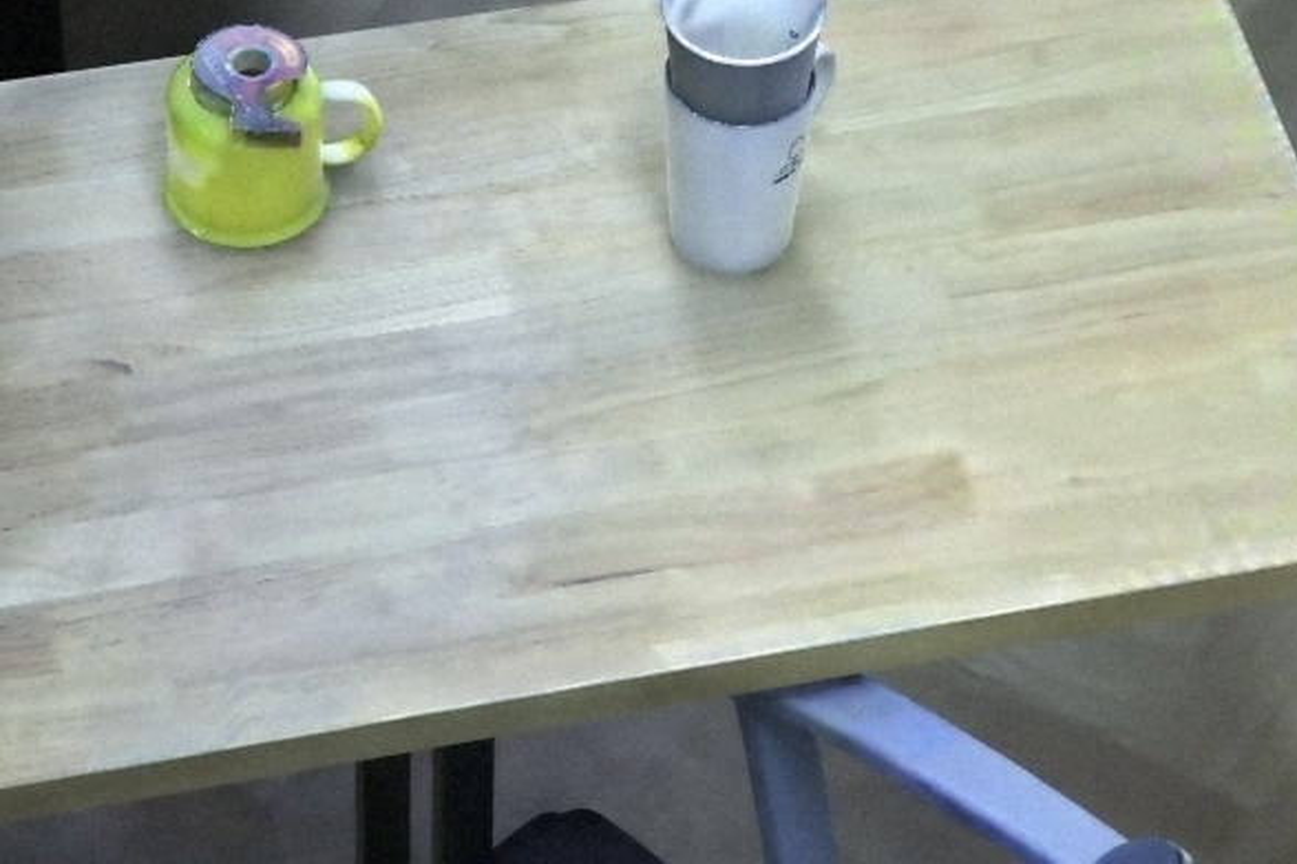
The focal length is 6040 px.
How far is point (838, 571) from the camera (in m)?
3.284
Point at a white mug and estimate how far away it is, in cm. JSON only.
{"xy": [739, 191], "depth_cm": 337.4}
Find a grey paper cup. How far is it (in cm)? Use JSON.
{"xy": [734, 38], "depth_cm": 339.4}
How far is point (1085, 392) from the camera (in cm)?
339.2
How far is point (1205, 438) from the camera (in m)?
3.375
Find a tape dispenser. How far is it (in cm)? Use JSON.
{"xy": [246, 109], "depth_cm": 334.8}
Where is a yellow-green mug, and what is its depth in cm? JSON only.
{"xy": [264, 199], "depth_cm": 339.2}
